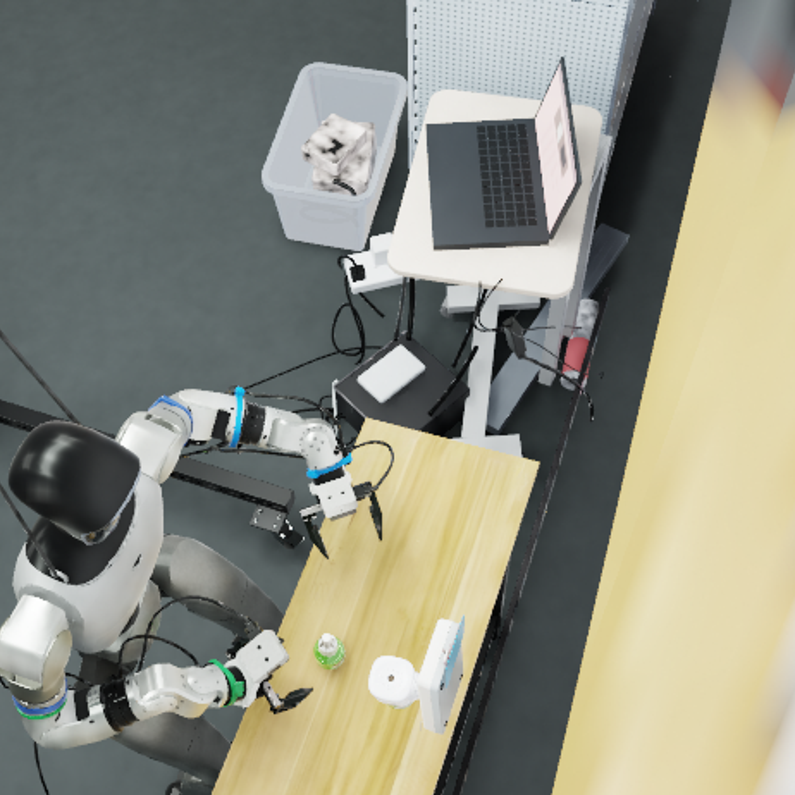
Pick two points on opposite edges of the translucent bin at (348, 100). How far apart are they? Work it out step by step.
Actual size ~ 44.8 cm
Opposite edges: (303, 240), (358, 67)
Apparent size = sqrt((358 - 303)**2 + (240 - 67)**2) = 182 px
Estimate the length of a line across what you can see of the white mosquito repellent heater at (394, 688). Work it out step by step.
Actual size ~ 5.9 cm
Opposite edges: (394, 657), (394, 705)
Apparent size = 705 - 657 = 48 px
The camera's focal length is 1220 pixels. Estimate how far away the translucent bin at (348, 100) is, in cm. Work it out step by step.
Distance = focal length * actual size / apparent size = 1220 * 44.8 / 182 = 300.3 cm
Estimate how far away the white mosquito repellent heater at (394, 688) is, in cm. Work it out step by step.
Distance = focal length * actual size / apparent size = 1220 * 5.9 / 48 = 150.0 cm
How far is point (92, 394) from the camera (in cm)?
289.7
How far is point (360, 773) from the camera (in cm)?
173.6
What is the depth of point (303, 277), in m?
3.02
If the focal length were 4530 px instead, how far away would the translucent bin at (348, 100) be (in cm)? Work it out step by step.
Distance = focal length * actual size / apparent size = 4530 * 44.8 / 182 = 1115.1 cm
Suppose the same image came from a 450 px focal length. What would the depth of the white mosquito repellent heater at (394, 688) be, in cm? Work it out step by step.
Distance = focal length * actual size / apparent size = 450 * 5.9 / 48 = 55.3 cm
